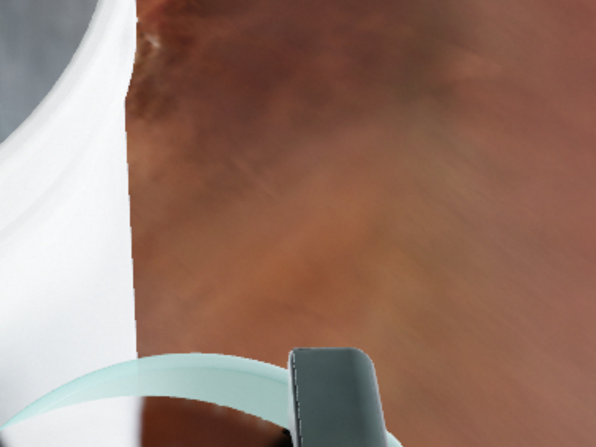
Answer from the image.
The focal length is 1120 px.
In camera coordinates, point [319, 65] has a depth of 0.365 m.
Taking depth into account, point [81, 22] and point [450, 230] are 0.177 m apart.
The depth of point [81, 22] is 0.192 m.
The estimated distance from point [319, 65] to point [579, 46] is 0.087 m.
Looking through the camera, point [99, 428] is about 0.086 m away.
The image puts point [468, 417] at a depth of 0.321 m.
